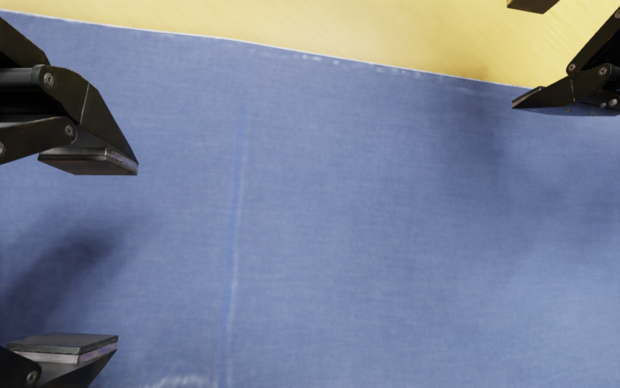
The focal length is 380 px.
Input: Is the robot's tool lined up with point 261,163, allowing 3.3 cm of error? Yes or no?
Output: no
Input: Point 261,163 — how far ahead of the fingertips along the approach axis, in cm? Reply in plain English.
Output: Depth-wise, along the approach, point 261,163 lies in front of the fingers by 6.2 cm.
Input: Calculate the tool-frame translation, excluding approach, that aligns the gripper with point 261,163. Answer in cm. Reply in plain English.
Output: Aligning the claw with point 261,163 in the gripper frame takes 5.4 cm to the right and 5.4 cm up.
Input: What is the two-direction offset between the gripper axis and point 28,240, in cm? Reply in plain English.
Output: Depth aside, aligning with point 28,240 needs a move of 6.2 cm to the left and 0.7 cm up.
